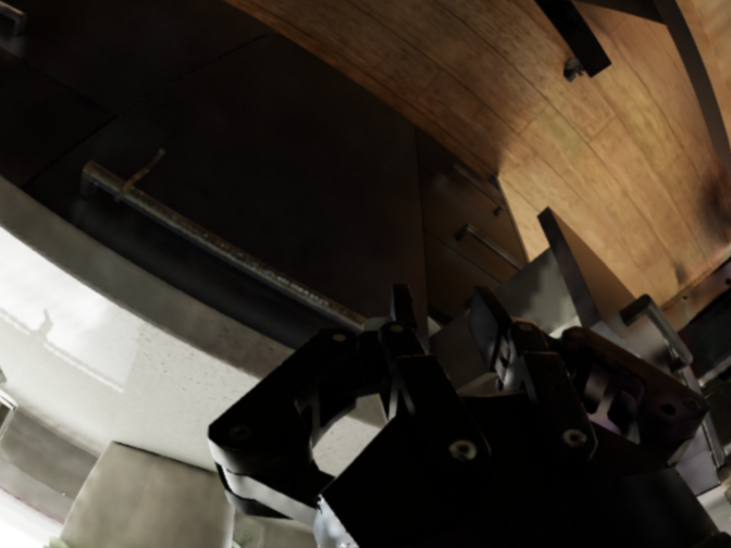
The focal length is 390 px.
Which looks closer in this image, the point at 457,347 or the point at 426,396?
the point at 426,396

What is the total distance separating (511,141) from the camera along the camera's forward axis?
102.4 cm

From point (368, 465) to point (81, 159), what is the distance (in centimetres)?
34.7

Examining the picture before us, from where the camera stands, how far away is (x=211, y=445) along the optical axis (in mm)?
75

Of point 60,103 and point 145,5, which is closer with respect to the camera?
point 60,103

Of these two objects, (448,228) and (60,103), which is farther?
(448,228)

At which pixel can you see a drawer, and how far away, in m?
[458, 212], 0.717 m

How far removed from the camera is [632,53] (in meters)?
0.777

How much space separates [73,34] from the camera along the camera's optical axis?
340 mm

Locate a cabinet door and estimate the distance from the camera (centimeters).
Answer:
[69,32], 33.7 centimeters

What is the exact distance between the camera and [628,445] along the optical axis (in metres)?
0.073

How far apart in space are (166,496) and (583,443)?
50.9cm

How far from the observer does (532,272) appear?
0.369 meters

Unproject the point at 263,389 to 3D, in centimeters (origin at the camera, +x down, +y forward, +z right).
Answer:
(2.9, 9.2, -2.5)

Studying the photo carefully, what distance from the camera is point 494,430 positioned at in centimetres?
8.2

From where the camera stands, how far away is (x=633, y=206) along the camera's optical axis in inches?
43.70

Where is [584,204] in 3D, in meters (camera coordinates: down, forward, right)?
(-0.226, 1.135, 0.735)

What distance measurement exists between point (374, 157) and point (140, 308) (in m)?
0.494

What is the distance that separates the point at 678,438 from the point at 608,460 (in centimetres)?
3.1
